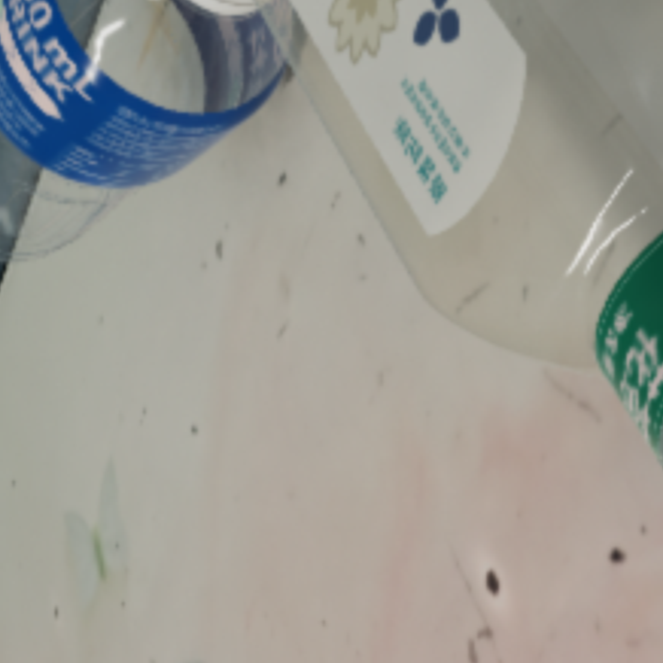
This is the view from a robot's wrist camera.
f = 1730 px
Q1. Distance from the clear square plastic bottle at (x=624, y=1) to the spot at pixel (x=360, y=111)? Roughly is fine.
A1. 2 inches

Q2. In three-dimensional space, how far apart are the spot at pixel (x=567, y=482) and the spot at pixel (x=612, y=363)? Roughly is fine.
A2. 3 inches

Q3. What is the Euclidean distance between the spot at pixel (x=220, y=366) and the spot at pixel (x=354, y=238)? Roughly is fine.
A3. 3 inches

